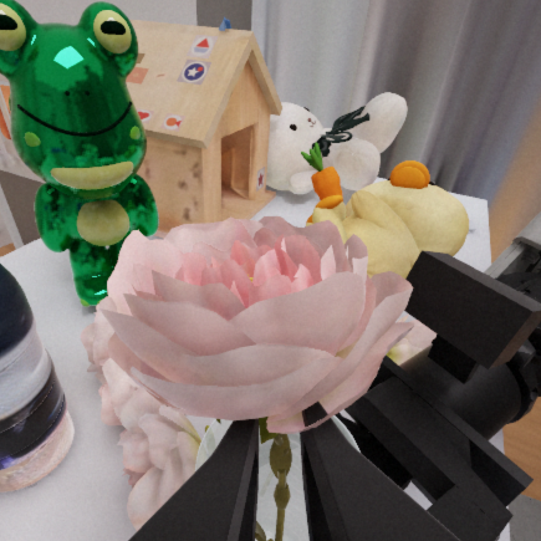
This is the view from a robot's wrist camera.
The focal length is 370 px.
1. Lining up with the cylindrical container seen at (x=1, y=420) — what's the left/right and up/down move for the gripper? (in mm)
left 157 millimeters; down 78 millimeters
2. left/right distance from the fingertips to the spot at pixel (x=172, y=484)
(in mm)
left 56 millimeters
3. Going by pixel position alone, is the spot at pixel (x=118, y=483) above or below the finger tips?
below
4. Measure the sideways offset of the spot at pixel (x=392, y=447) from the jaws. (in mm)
right 55 millimeters
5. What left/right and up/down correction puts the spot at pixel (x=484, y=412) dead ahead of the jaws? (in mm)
right 104 millimeters; down 51 millimeters
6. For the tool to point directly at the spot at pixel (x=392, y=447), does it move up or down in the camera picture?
down
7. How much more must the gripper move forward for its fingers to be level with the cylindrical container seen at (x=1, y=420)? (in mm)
about 68 millimeters
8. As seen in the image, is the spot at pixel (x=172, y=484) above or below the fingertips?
below
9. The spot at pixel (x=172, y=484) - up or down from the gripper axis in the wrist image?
down
